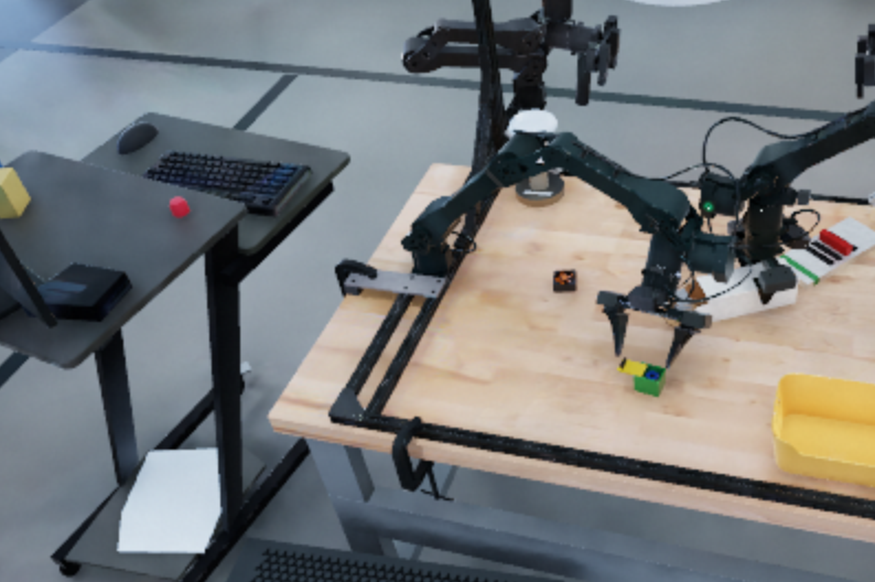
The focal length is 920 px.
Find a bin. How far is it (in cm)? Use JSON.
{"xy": [862, 437], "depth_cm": 137.8}
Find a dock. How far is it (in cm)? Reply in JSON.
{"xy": [98, 287], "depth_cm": 152.5}
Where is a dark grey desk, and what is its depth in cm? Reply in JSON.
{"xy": [80, 212], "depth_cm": 175.5}
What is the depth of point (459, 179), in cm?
197.1
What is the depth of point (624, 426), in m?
1.439
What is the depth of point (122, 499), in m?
2.370
